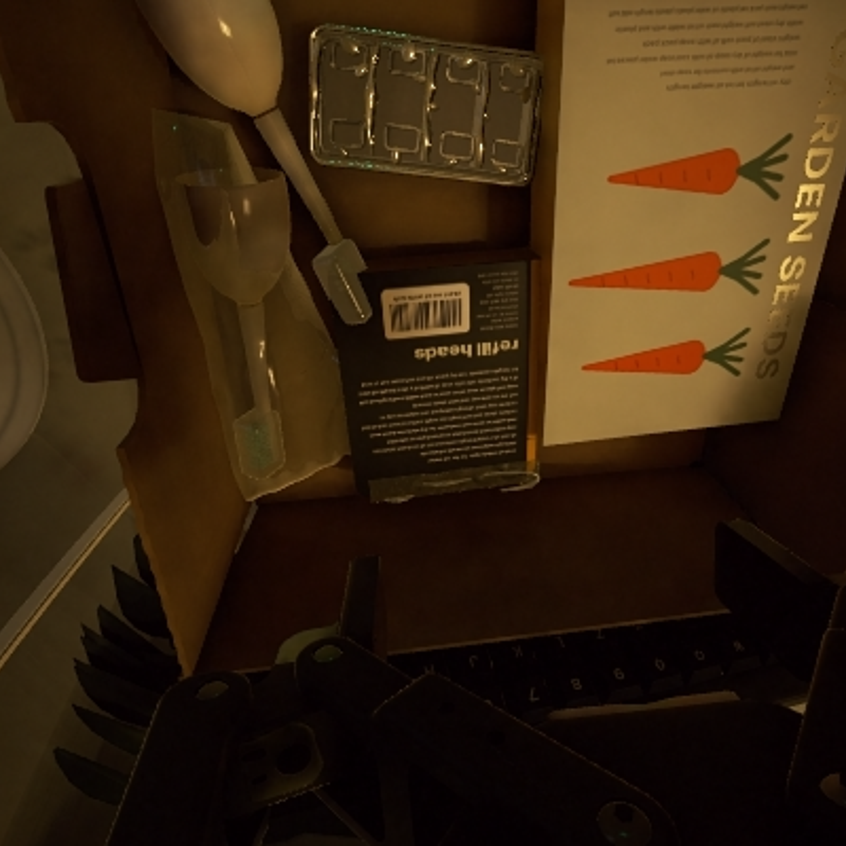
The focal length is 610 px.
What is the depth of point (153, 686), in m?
0.24
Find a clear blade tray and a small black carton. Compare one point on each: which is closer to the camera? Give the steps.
Clear blade tray: at (464, 106), depth ≈ 21.4 cm
Small black carton: at (430, 326), depth ≈ 24.2 cm
Comparison: 21.4 < 24.2
Answer: clear blade tray
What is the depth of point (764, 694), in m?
0.26
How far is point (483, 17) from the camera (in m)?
0.21
